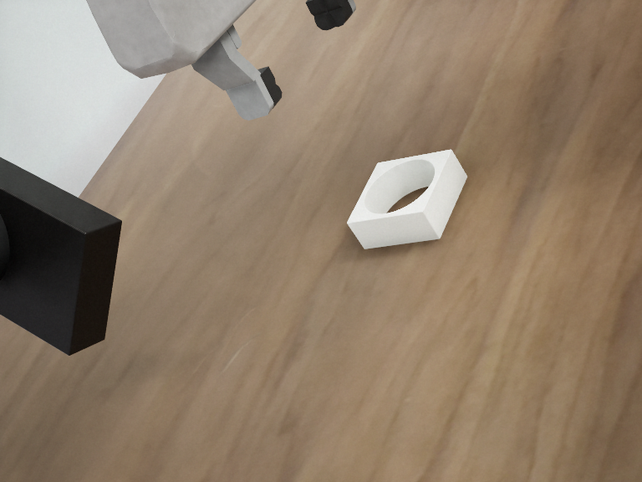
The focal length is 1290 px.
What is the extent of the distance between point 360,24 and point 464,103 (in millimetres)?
174

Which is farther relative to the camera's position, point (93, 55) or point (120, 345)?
point (93, 55)

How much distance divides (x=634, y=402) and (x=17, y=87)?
544 millimetres

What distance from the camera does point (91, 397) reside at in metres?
0.709

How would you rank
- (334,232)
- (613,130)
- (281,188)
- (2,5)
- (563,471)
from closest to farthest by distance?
(563,471), (613,130), (334,232), (281,188), (2,5)

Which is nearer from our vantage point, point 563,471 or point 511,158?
point 563,471

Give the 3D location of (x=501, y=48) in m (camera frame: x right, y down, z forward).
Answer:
(0.107, -0.113, 0.760)

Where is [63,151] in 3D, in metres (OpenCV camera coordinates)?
(-0.184, -0.064, 0.924)

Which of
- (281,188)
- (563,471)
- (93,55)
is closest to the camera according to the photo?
(563,471)

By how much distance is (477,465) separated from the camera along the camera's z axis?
1.706 ft

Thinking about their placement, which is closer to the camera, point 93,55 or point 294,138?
point 294,138

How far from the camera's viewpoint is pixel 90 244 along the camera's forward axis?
399mm

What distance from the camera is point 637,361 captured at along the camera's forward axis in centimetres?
51.7

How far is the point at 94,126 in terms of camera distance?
3.118 feet

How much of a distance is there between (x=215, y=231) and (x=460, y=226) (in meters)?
0.184

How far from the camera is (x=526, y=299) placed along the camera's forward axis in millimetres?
580

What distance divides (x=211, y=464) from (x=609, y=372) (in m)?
0.198

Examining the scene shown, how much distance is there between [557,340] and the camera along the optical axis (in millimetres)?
550

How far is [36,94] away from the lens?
90.9cm

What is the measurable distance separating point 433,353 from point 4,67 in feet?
1.445

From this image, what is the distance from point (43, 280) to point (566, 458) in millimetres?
215

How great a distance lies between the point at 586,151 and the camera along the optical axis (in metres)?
0.640

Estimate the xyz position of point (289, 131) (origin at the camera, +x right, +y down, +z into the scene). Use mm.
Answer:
(-20, -70, 821)
